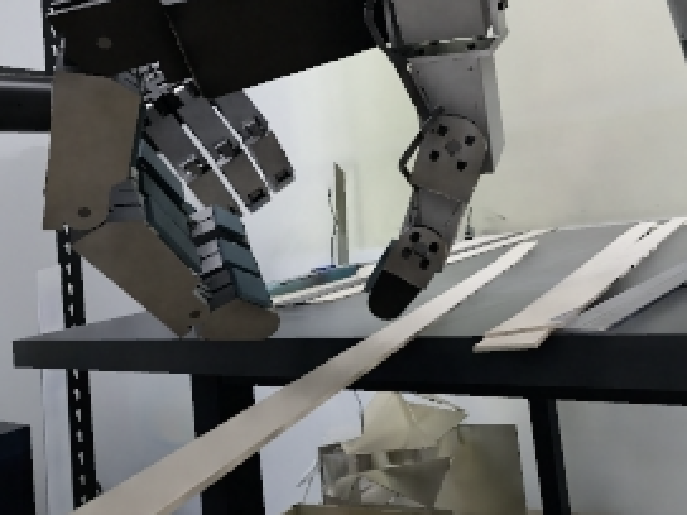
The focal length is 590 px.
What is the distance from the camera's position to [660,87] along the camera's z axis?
2.822 ft

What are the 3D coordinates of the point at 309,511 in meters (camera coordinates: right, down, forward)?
(-0.023, 0.333, 0.928)

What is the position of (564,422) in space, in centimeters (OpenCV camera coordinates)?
(41.4, 29.5, 108.0)

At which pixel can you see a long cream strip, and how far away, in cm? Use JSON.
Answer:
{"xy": [546, 309], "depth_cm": 28.6}

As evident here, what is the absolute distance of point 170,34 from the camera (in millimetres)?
207

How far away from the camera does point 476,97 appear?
191 mm

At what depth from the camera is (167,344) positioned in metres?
0.45

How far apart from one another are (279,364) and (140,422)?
178.3 centimetres

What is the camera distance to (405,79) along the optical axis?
0.634ft

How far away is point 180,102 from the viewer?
2.021 ft

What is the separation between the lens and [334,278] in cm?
62.4

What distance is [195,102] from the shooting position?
23.24 inches

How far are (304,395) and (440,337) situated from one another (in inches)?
3.54

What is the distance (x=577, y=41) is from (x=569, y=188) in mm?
267
